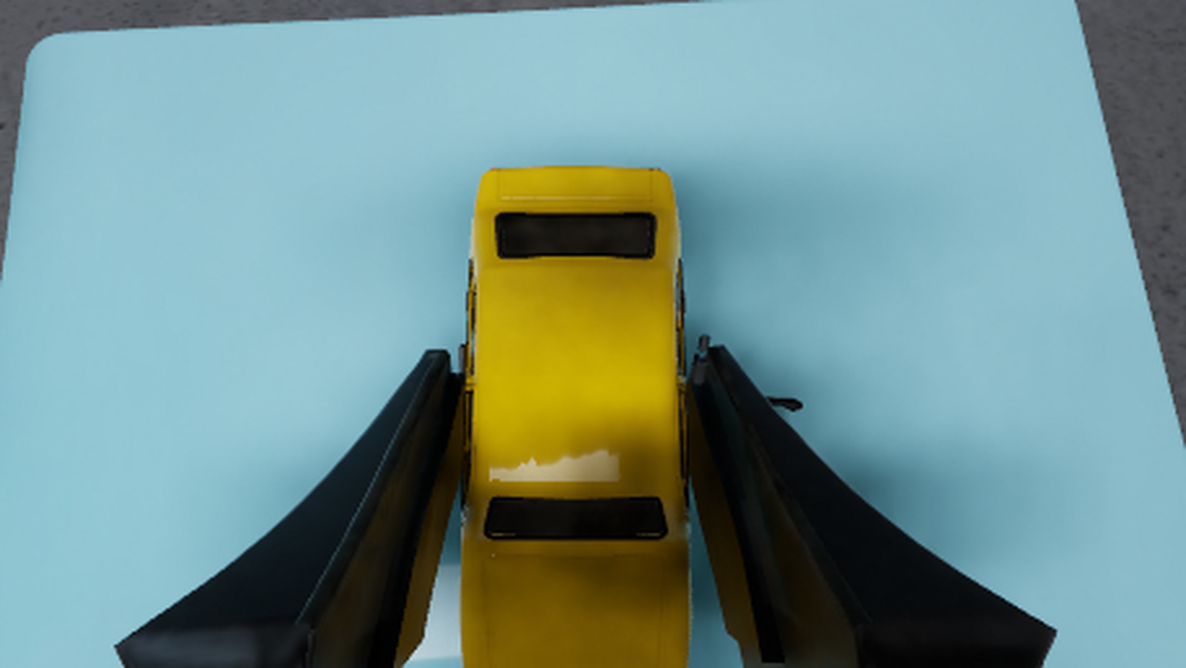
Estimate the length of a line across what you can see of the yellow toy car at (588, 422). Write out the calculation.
Real span ≈ 4.1 cm
Edges: (464, 422), (686, 422)
Span in the image = 686 - 464 = 222 px
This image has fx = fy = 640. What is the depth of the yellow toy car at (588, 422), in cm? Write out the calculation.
Depth = focal length * real span / span in the image = 640 * 4.1 / 222 = 11.8 cm
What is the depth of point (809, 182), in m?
0.17
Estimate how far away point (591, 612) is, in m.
0.12
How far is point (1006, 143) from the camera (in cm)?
17.3
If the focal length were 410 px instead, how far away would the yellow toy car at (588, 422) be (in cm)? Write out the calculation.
Depth = focal length * real span / span in the image = 410 * 4.1 / 222 = 7.6 cm
